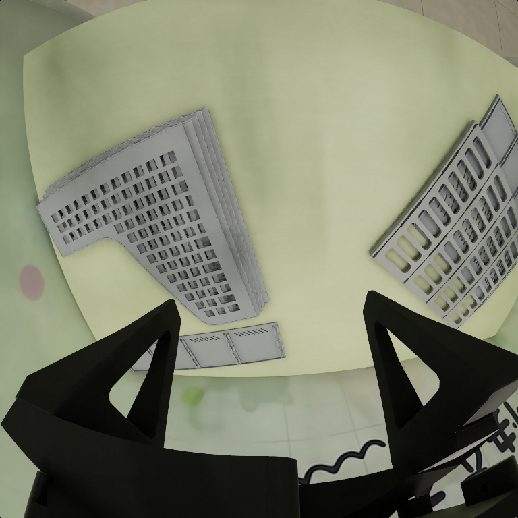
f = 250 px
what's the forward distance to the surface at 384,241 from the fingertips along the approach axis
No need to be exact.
18 cm
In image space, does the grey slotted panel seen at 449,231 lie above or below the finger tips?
above
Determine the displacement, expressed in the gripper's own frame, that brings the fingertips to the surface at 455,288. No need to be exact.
right 33 cm, down 14 cm and forward 18 cm
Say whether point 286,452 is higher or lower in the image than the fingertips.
lower
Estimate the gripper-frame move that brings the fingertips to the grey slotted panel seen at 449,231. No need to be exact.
right 27 cm, down 4 cm and forward 18 cm
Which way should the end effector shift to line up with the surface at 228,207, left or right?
left
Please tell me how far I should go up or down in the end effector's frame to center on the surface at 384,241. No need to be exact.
down 6 cm
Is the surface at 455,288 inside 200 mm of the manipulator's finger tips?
nope
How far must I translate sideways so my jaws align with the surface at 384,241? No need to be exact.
right 15 cm
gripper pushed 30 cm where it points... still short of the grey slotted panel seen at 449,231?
nope
